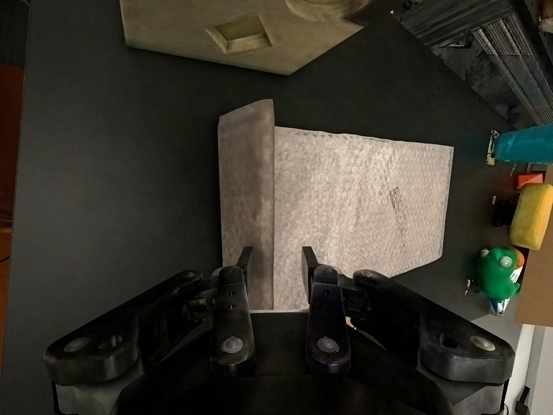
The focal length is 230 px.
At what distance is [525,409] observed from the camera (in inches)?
34.78

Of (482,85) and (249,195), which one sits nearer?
(249,195)

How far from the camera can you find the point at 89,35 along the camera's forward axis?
15.4cm

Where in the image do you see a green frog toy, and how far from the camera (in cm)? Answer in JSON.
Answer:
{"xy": [499, 272], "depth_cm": 51.2}

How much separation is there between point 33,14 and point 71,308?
0.194 metres

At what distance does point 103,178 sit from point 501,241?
2.877 ft

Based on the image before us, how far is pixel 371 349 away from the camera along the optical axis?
0.069m

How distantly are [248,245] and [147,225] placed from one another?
0.088m

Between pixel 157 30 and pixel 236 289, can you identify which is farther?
pixel 157 30

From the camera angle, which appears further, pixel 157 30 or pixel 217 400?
pixel 157 30

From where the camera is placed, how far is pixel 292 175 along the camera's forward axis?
0.246 metres

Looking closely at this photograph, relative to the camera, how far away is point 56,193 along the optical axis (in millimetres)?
157

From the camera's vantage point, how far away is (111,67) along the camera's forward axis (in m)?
0.162

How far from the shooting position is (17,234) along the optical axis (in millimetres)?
150

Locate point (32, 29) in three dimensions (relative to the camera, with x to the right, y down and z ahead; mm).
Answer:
(-150, -109, 141)

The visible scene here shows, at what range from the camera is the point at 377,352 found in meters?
0.068

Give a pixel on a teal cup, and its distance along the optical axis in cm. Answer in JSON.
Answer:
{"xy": [523, 145], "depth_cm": 47.0}

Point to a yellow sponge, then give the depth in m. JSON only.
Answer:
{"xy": [525, 221], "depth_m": 0.508}

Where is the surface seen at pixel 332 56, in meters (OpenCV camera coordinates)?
(0.063, -0.169, 0.258)

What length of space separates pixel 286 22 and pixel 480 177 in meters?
0.568
